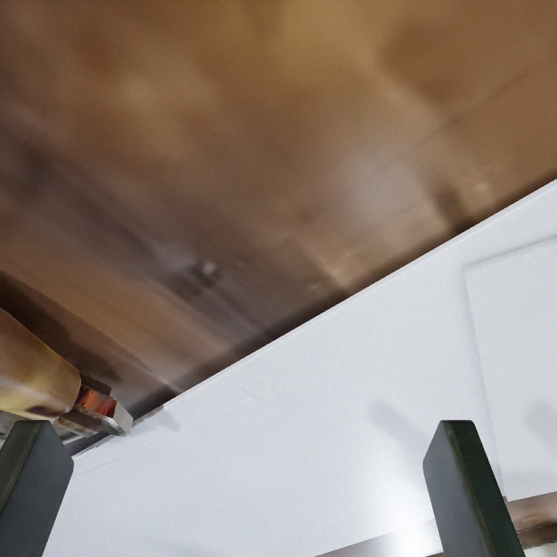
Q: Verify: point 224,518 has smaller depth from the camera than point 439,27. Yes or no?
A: no
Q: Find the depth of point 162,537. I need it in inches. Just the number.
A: 15.6
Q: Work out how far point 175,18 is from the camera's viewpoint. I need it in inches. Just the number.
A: 5.3
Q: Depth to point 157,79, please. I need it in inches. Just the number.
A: 5.7
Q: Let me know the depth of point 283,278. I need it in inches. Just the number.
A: 8.2
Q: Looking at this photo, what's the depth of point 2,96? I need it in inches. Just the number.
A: 5.8
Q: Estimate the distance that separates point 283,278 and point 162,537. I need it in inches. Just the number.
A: 12.5
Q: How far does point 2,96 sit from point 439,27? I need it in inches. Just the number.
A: 5.6
